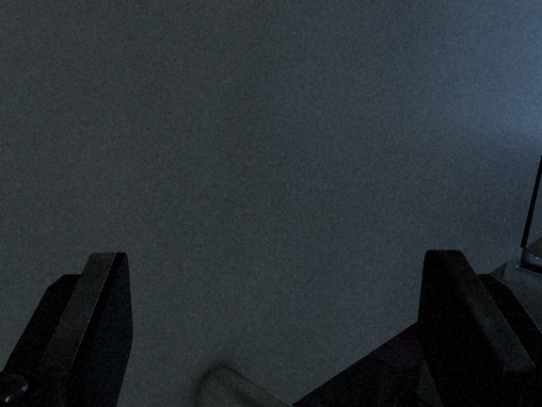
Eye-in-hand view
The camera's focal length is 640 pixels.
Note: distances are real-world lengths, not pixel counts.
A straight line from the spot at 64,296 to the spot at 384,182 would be 0.986 meters long.
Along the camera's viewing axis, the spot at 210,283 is 0.809 meters out.
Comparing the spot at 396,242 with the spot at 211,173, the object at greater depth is the spot at 396,242.
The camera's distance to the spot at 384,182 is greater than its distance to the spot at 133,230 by 0.385 meters.
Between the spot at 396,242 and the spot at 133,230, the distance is 0.613 meters.
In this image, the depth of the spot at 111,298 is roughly 0.110 meters.
